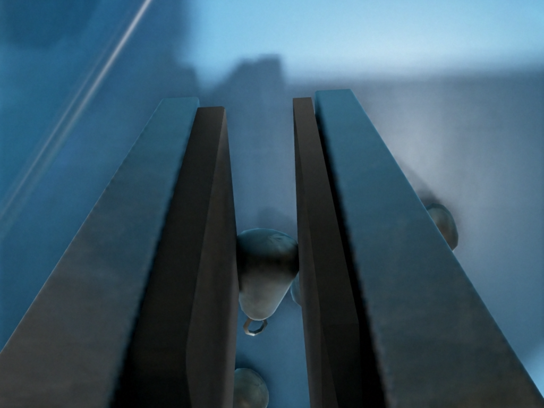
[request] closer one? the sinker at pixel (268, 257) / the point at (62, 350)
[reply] The point at (62, 350).
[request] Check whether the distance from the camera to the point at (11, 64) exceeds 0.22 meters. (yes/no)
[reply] No.
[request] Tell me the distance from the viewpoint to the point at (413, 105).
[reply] Approximately 0.107 meters.
